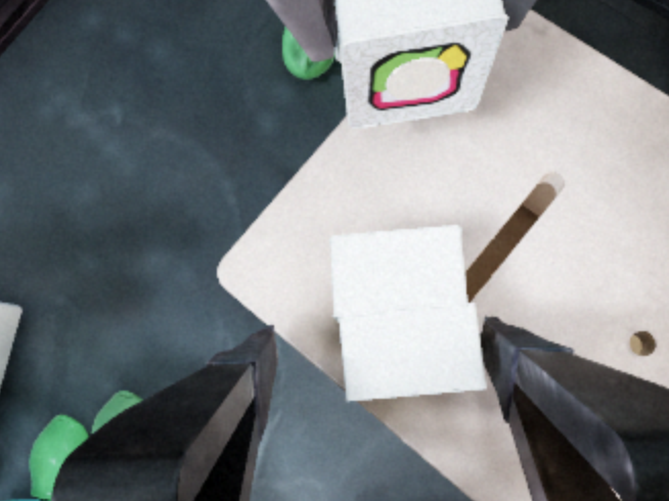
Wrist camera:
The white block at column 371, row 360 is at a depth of 123 mm.
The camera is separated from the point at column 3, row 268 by 305 mm.
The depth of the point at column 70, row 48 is 343 mm.
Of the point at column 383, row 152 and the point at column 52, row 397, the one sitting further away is the point at column 52, row 397.
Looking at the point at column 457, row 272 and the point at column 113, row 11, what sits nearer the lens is the point at column 457, row 272.
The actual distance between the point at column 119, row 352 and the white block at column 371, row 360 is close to 211 mm.
